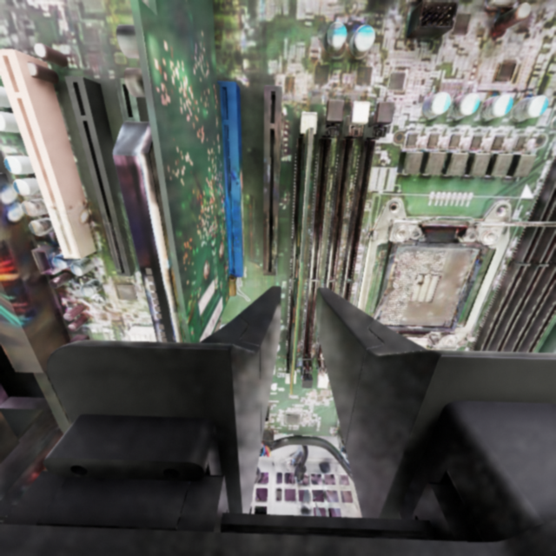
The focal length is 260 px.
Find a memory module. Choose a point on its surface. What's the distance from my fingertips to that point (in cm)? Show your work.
Where the fingertips would meet: pixel (298, 298), depth ≈ 11.3 cm
Memory module: pixel (296, 316), depth ≈ 12.7 cm
Ahead = object depth - fingertip depth = 12.7 - 11.3 = 1.4 cm
Right of the fingertips ≈ 0.0 cm
Down from the fingertips ≈ 1.0 cm
Total distance = √(ahead² + right² + down²) = √(1.4² + 0.0² + 1.0²) = 1.7 cm
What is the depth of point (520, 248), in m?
0.142
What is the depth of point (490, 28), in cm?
10.6
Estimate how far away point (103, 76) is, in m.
0.114
